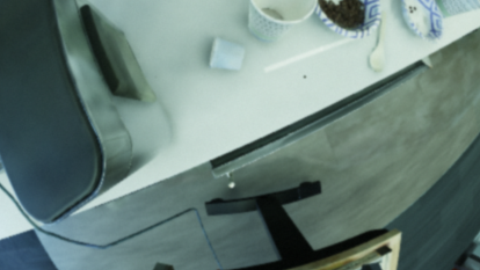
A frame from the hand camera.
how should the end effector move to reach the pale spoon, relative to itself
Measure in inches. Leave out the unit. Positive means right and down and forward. [8.6, -4.8, 13.0]
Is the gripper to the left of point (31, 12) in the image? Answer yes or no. No
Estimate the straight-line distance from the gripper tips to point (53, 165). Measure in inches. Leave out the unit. 6.1
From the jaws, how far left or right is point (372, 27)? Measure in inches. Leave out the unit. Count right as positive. 7.5
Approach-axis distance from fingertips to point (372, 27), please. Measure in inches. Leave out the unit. 12.0
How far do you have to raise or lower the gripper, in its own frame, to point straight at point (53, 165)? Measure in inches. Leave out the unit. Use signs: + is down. -1.4
